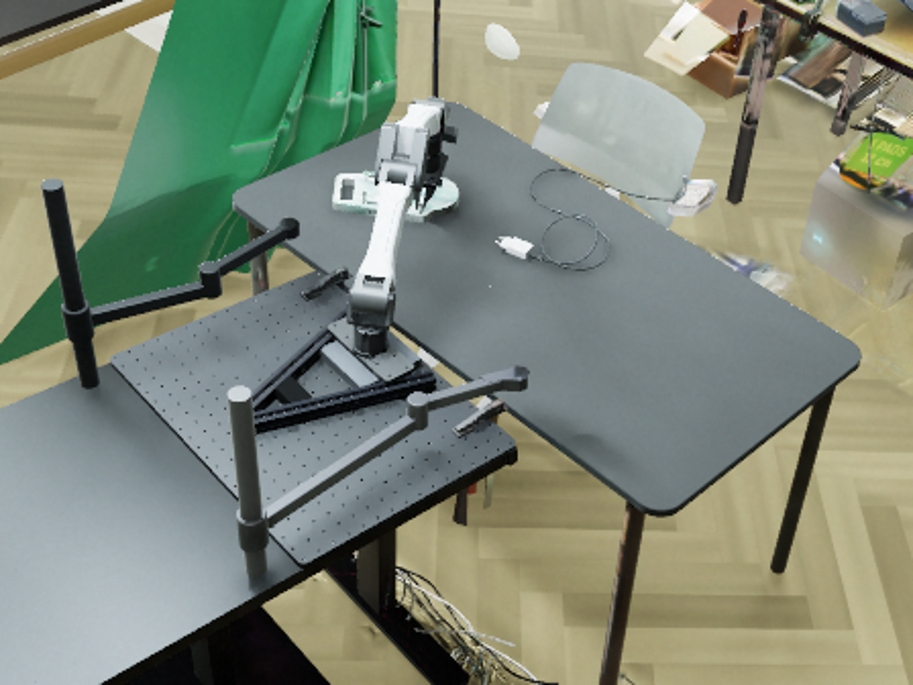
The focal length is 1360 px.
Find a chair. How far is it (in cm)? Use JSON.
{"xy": [663, 143], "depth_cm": 351.2}
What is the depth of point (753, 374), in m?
2.804
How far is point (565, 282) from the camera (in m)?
2.963
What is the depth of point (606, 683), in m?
2.873
